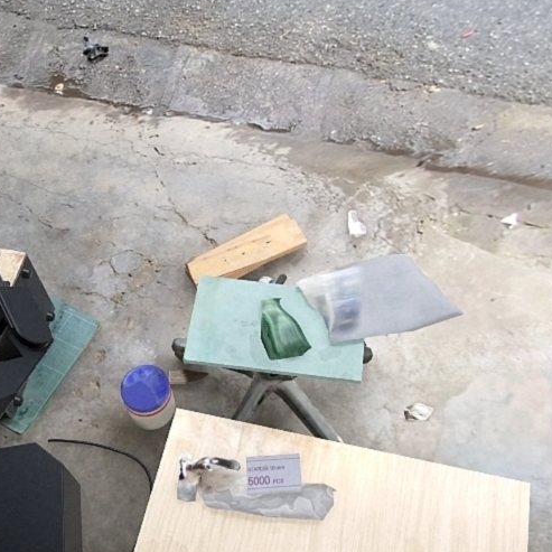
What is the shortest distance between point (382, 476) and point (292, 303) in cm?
47.7

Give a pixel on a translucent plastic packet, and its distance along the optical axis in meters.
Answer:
[347, 292], 1.888 meters

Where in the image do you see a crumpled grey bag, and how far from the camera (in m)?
(212,486), 1.862 m

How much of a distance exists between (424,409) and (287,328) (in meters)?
0.58

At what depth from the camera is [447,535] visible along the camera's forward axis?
1846 mm

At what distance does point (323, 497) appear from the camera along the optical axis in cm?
185.8

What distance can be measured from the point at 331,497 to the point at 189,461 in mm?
354

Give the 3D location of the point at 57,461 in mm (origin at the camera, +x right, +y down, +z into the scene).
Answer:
(-512, 436, 1861)

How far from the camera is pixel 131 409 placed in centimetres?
201.2

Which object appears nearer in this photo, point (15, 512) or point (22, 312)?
point (22, 312)

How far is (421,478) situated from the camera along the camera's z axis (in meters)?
1.91

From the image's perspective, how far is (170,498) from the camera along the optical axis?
74.03 inches

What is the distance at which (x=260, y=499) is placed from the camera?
1850 mm

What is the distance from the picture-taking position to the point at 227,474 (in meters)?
1.87

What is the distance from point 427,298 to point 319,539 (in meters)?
0.62

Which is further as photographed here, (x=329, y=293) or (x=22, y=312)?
(x=329, y=293)

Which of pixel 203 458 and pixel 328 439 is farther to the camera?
pixel 328 439

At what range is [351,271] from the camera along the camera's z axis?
6.277ft

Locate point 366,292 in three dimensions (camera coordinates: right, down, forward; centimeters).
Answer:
(22.4, 4.1, 188.5)
